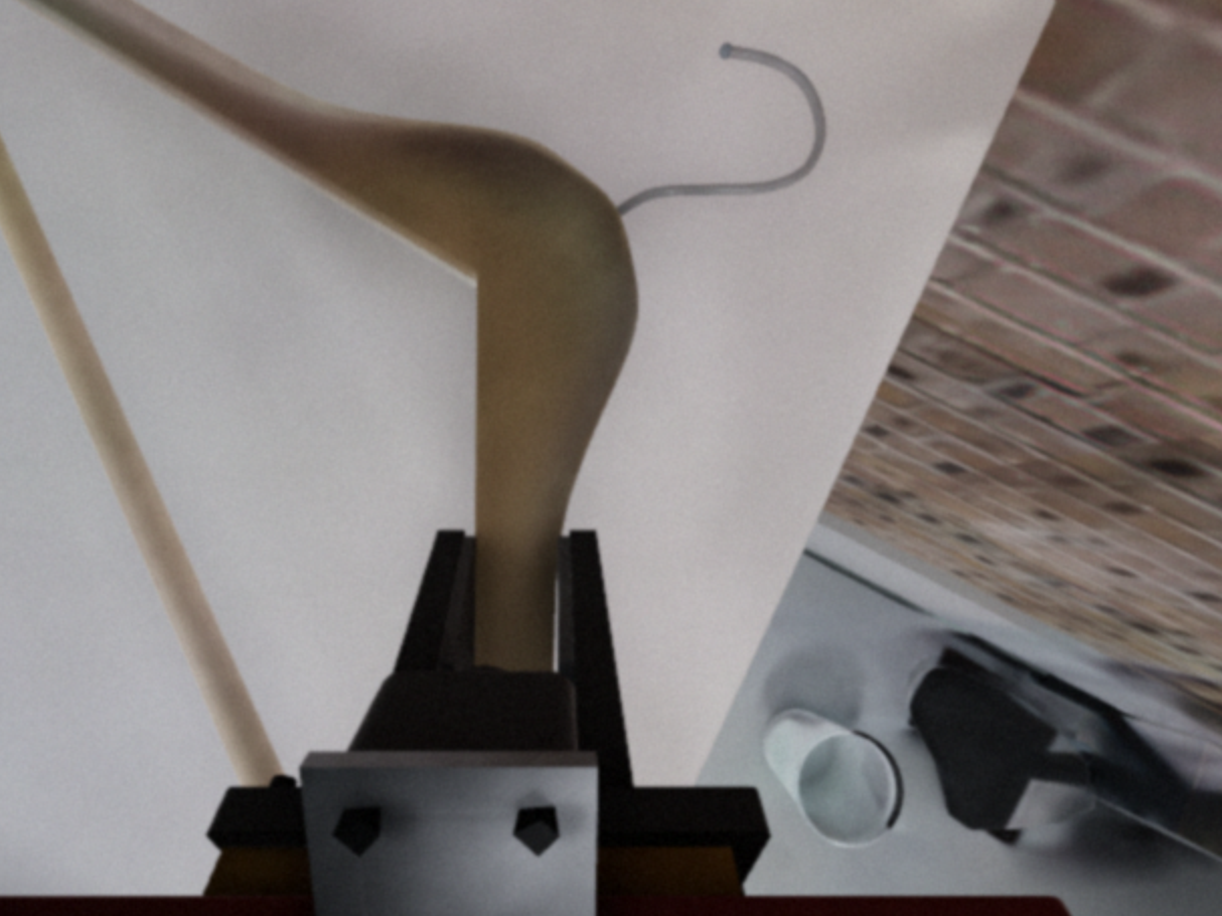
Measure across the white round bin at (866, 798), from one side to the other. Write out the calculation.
Real size: about 26.3 cm
Edges: (794, 799), (881, 743)
Size in pixels = sqrt((881 - 794)^2 + (799 - 743)^2) = 103 px
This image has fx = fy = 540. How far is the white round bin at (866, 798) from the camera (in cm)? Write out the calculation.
Distance = focal length * real size / size in pixels = 540 * 26.3 / 103 = 137.9 cm
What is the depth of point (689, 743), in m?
0.185
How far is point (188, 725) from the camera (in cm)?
18.2
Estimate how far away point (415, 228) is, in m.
0.147
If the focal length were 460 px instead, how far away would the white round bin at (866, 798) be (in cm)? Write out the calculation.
Distance = focal length * real size / size in pixels = 460 * 26.3 / 103 = 117.5 cm
